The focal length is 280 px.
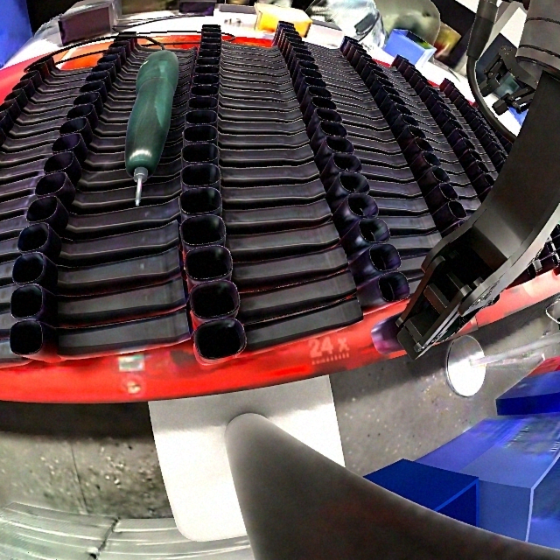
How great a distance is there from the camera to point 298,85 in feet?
1.058

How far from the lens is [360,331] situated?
0.826 feet

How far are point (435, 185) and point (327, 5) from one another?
60.4 cm

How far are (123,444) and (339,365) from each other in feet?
2.952

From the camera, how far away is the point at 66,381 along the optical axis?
0.174m

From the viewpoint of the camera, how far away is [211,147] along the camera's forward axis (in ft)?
0.740

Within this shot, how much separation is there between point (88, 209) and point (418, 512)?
1.106 ft

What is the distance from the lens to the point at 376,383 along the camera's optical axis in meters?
1.017

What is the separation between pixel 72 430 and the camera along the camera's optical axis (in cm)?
69.3

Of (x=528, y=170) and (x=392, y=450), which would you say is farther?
(x=392, y=450)

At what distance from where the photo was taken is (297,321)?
22.2cm

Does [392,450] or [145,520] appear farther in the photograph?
[392,450]

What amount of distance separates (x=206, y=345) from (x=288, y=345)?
0.213ft

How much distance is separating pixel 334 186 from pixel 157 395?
237 millimetres

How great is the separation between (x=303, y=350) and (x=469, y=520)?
0.977 meters

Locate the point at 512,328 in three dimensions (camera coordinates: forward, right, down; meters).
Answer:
(1.331, 1.464, 0.306)

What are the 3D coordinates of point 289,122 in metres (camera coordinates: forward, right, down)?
(0.308, 0.011, -0.194)

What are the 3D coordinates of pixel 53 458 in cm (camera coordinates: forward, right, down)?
(62.8, -80.9, 63.7)

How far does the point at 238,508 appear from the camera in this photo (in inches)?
21.10

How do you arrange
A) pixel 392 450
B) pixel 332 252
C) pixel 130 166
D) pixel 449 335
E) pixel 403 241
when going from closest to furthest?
pixel 449 335 → pixel 130 166 → pixel 332 252 → pixel 403 241 → pixel 392 450

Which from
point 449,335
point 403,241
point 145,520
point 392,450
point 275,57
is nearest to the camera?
point 449,335

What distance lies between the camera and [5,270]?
16.9 cm

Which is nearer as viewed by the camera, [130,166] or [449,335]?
[449,335]
